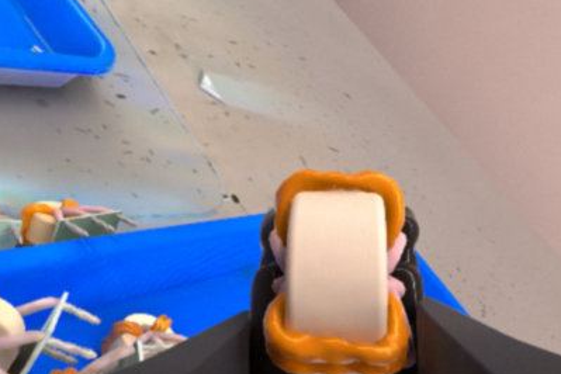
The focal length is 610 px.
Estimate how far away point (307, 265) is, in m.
0.074
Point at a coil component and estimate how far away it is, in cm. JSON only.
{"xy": [342, 366], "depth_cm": 7.4}
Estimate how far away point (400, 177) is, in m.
0.632
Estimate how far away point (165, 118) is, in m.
0.408
